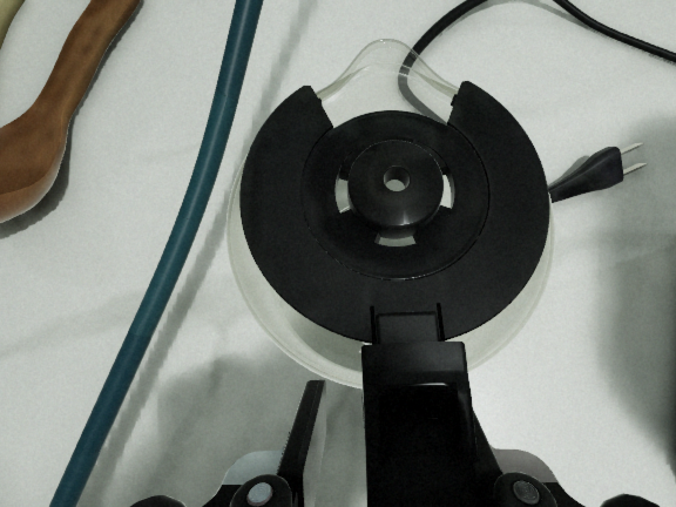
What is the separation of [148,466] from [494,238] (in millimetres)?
194

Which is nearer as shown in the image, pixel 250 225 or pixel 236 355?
pixel 250 225

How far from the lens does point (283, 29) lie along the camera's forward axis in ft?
0.797

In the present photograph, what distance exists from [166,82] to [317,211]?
20.4 cm

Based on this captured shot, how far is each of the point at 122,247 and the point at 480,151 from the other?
202 mm

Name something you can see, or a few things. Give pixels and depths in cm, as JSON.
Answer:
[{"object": "teal cable", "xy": [163, 286], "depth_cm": 13.5}]

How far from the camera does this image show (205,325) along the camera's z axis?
0.189m

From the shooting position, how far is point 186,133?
0.736 ft

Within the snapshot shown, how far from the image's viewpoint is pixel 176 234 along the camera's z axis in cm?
13.4

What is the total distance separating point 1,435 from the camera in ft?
0.600

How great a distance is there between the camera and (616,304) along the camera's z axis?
172 millimetres

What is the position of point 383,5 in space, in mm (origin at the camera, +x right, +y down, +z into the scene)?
(35, -185, 243)

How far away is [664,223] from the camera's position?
0.182 metres

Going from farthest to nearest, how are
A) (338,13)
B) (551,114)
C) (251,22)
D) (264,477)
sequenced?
(338,13) > (551,114) > (251,22) > (264,477)

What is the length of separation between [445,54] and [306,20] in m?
0.104

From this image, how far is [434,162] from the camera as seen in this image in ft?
0.315

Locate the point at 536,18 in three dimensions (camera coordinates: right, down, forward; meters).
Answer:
(0.149, -0.175, 0.230)

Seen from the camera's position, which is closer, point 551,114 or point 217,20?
point 551,114
